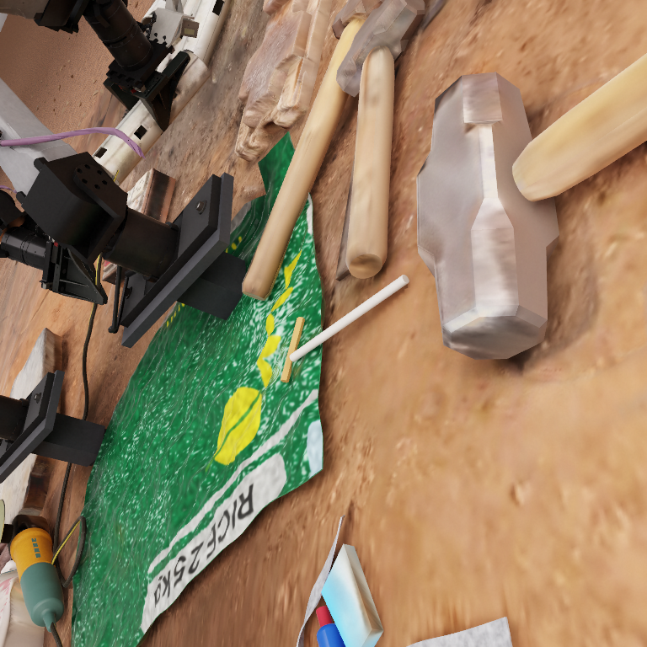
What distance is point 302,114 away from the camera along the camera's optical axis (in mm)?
915

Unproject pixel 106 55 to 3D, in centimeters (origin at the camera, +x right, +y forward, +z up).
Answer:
(-75.8, 249.3, 93.8)

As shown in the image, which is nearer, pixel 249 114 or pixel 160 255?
pixel 160 255

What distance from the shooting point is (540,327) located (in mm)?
354

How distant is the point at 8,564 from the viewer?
1358mm

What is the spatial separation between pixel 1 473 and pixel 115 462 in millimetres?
250

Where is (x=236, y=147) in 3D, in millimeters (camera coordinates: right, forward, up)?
(-127, 1040, 256)

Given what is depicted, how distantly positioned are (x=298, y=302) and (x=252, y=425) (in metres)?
0.12

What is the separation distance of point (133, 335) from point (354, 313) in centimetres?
37.5

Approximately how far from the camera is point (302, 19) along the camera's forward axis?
928 millimetres

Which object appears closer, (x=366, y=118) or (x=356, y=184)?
(x=356, y=184)

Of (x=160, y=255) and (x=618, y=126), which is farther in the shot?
(x=160, y=255)

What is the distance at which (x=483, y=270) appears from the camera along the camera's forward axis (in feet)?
1.16

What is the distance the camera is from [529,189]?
0.37m

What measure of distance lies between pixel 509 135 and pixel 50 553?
1.05 m

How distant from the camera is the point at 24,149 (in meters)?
0.72

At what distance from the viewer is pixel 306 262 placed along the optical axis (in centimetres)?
68.2
